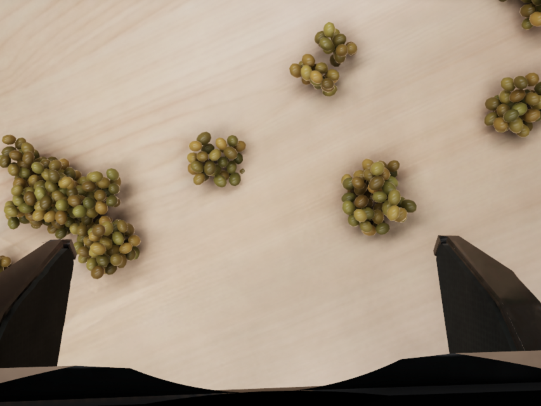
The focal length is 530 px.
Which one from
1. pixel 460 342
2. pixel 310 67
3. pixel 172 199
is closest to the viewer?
pixel 460 342

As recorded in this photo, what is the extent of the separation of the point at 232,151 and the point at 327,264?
0.167 feet

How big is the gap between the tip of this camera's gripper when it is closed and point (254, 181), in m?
0.069

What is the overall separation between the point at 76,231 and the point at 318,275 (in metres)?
0.087

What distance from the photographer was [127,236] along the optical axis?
0.196m

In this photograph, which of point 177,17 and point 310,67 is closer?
point 310,67

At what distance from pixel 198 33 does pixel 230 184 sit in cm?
5.7

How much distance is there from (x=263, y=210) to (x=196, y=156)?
1.18 inches

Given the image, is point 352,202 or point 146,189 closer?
point 352,202

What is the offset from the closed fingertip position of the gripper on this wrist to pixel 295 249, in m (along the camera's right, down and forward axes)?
(0.011, 0.007, 0.063)

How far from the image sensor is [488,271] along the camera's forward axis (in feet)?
0.334

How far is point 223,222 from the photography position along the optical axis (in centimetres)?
19.1

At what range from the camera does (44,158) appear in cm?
20.6

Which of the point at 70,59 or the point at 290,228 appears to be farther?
the point at 70,59

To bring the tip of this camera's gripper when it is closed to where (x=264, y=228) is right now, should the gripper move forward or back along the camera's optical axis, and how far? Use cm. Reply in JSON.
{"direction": "forward", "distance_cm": 6.6}

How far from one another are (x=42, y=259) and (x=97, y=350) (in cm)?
10.2

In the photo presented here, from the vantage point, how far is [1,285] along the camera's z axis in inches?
3.92

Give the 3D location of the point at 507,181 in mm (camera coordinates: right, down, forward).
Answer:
(77, -7, 172)

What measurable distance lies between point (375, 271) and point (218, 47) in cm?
9.8

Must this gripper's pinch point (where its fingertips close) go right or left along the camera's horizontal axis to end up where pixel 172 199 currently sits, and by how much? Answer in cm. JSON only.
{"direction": "left", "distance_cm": 3.4}

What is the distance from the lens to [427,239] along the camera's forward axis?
17.6 centimetres

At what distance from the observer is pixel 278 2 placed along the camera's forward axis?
19.0 cm

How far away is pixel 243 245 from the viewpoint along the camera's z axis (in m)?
0.190

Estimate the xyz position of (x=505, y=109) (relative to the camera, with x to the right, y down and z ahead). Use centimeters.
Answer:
(7.2, -2.9, 16.4)

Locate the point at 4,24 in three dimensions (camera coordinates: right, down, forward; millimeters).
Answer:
(-106, -71, 214)

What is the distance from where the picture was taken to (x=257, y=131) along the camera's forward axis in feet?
0.623

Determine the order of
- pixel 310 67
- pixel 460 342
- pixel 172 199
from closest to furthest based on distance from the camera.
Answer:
pixel 460 342 < pixel 310 67 < pixel 172 199
